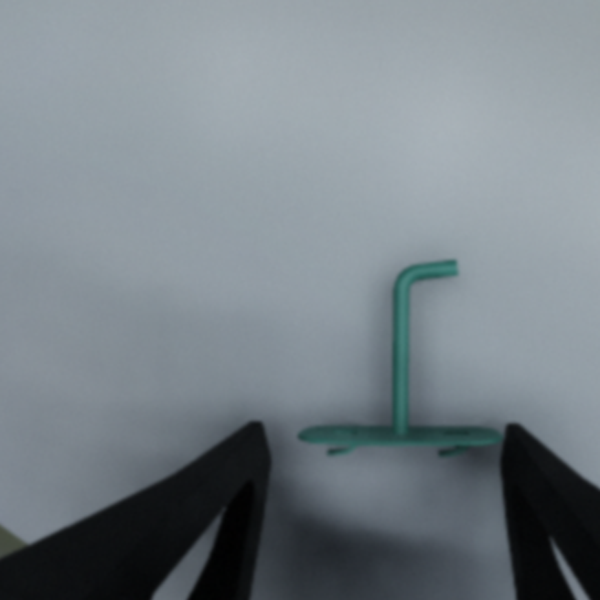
Distance of the green hook assembly near (400,387) from the lens in meters? Leave out the unit.
=> 0.101
I want to know how far the point at (545,583) is from the camera. [meters] Leave out the unit.
=> 0.074
Estimate the camera's range to the point at (517,521). [meters] Leave out the unit.
=> 0.085
What's the depth of the point at (521,537) in this frame in meters? Leave out the unit.
=> 0.083
